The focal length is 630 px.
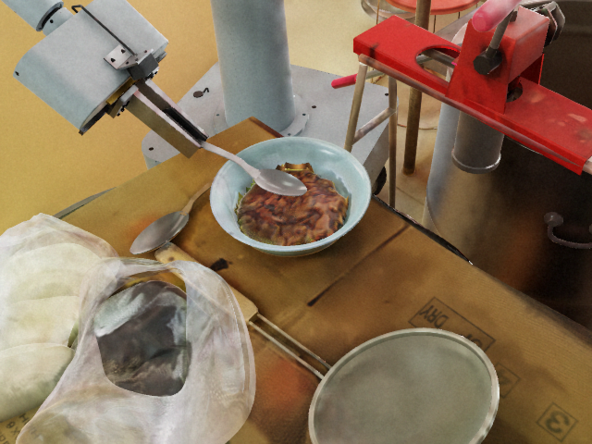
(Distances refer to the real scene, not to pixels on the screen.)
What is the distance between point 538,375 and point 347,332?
18.1cm

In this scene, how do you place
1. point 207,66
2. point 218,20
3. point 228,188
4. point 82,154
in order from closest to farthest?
point 228,188
point 218,20
point 82,154
point 207,66

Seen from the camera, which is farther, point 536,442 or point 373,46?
point 373,46

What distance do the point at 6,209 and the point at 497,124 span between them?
4.453 feet

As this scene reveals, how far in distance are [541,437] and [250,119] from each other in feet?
1.777

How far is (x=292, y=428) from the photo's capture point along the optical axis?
1.854 feet

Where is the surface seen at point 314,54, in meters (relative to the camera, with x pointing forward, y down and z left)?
(2.471, -0.655, -0.070)

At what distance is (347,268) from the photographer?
2.230 ft

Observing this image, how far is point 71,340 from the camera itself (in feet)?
2.076

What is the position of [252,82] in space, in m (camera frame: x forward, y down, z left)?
(1.478, -0.325, 0.100)

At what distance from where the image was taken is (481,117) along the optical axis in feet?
2.395

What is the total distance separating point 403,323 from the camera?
0.627 meters

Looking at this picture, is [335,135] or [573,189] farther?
[335,135]

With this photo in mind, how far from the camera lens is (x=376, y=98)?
5.546 ft

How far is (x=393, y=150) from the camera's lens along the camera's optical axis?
108.0cm

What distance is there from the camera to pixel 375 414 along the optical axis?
566 millimetres

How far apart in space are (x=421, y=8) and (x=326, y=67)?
2.790 ft

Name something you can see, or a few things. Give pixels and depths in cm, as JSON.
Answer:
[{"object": "mesh sieve", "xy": [354, 403], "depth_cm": 57.4}, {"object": "spoon", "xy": [293, 184], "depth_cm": 70.1}, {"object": "red noodle press", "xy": [510, 51], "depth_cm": 66.3}]
